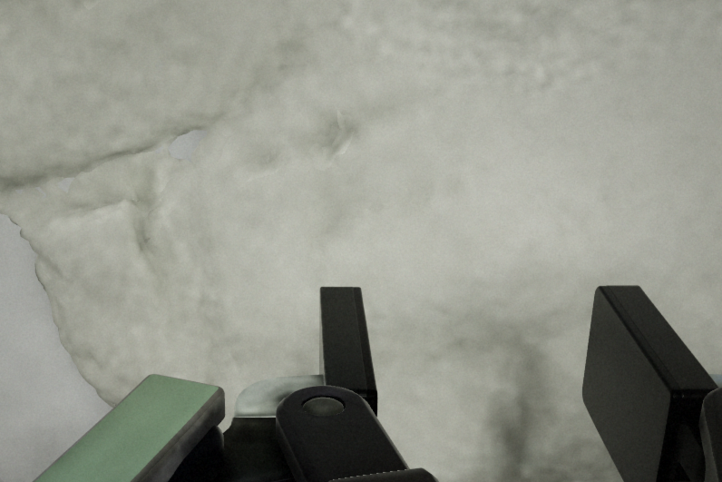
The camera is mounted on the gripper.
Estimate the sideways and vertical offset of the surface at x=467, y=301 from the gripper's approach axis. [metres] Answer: right by 0.005 and down by 0.011
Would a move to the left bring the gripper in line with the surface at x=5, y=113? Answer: yep
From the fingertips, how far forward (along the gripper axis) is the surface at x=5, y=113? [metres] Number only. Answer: 0.058
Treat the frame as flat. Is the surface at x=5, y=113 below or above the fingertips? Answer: above
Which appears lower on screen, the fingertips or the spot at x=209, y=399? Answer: the spot at x=209, y=399
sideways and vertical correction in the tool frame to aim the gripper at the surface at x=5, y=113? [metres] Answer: left by 0.091 and up by 0.023
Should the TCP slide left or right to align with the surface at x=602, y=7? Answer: right
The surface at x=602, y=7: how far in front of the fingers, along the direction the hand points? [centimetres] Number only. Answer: 5.0
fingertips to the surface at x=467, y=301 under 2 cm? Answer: nope
